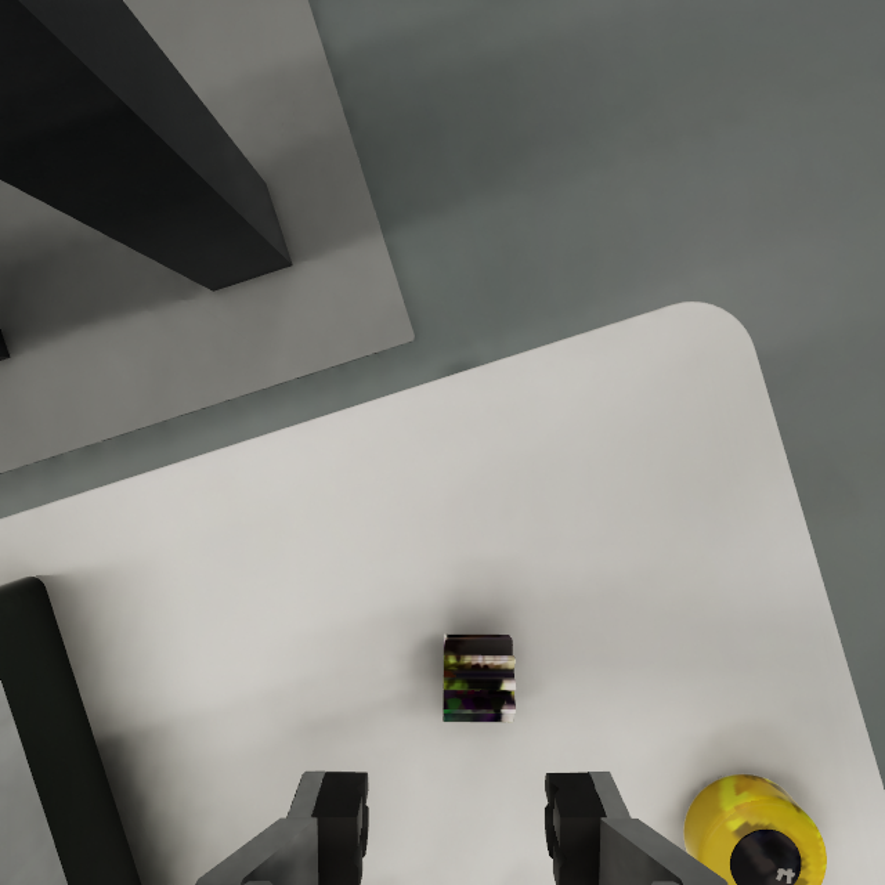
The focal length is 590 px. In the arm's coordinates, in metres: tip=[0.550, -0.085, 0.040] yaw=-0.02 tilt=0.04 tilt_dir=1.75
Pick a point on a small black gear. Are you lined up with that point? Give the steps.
Small black gear: at (479, 657)
Going straight down, the gripper lands at: (453, 669)
Error right in the image ~ 0.009 m
Error up in the image ~ 0.005 m
Image right, in the arm's axes = (cos(yaw), sin(yaw)) = (cos(-0.02), sin(-0.02)) = (1.000, -0.020)
Image up, in the arm's axes = (-sin(yaw), cos(yaw)) = (0.020, 1.000)
Move = error right * image right + error up * image up = 0.009 * (1.000, -0.020) + 0.005 * (0.020, 1.000) = (0.009, 0.005) m
Goal = tip + move = (0.550, -0.085) + (0.009, 0.005) = (0.559, -0.080) m
Length of the move = sqrt(0.009**2 + 0.005**2) = 0.010 m
Lined up (within 0.02 m)? 0.010 < 0.02, so yes
